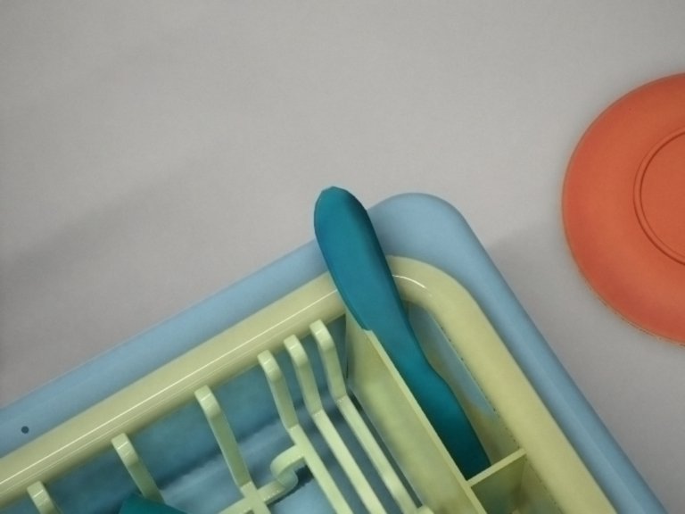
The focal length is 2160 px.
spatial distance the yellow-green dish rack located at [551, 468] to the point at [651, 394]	125 millimeters.
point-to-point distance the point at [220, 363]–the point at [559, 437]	91 millimeters.
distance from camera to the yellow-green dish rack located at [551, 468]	551 millimeters.
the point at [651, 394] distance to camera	668 millimeters.
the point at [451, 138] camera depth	709 millimeters.
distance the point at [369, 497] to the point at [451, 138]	158 millimeters.
